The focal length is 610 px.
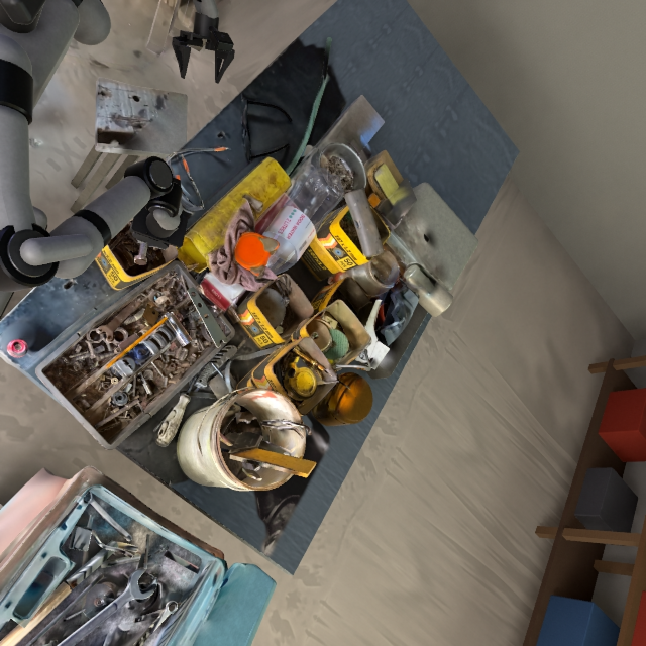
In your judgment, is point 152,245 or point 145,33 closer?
point 152,245

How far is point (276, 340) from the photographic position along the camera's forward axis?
4.735 feet

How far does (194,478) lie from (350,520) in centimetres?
150.4

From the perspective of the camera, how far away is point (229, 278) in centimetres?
141.8

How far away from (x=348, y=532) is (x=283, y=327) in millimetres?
1451

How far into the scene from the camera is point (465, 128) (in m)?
2.193

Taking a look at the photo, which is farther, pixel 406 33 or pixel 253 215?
pixel 406 33

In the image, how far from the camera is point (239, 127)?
1.615 metres

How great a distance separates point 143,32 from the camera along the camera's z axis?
8.378 ft

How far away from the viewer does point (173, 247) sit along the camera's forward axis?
132.8 centimetres

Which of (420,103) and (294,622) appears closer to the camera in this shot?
(420,103)

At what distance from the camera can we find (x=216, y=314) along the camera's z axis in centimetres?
142.3

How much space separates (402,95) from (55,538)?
1.669 m

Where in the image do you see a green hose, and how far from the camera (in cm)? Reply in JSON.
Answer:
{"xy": [323, 83], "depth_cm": 180.5}

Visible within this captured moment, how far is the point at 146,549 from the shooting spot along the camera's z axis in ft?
3.716

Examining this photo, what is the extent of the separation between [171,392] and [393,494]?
1776mm

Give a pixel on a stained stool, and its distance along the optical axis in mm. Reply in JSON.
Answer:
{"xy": [124, 129], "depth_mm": 1795}

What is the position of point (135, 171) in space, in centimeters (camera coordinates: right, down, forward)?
(-30.9, -25.1, 100.1)

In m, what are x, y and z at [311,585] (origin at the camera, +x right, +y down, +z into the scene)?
(-0.048, 1.082, 2.494)
